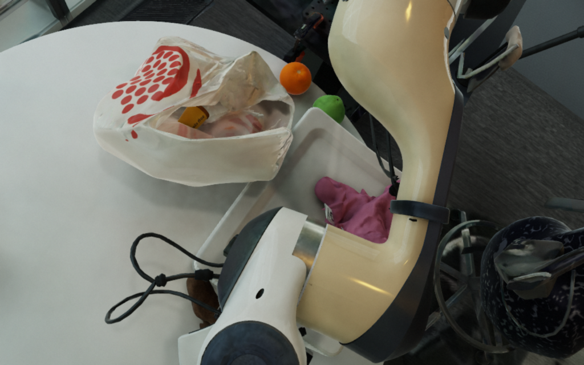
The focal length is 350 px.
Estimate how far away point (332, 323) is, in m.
0.29
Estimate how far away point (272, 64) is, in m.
0.85
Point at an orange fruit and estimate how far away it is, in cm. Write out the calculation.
Pixel: (292, 79)
Endpoints: (279, 78), (311, 78)
Span in the image = 311 − 279 = 32 px
True span ≈ 7.3 cm
Distance from the camera = focal length × true span ÷ span in the image = 350 × 7.3 ÷ 32 = 79.8 cm
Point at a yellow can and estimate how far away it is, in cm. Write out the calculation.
Pixel: (195, 116)
Endpoints: (183, 111), (201, 123)
Span in the image = √((201 − 183)² + (123 − 111)²) = 22 px
True span ≈ 4.2 cm
Distance from the camera = focal length × true span ÷ span in the image = 350 × 4.2 ÷ 22 = 66.8 cm
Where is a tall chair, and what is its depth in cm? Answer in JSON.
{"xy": [471, 278], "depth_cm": 149.0}
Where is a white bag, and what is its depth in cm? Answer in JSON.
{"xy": [228, 142], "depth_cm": 43.6}
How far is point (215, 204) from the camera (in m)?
0.72
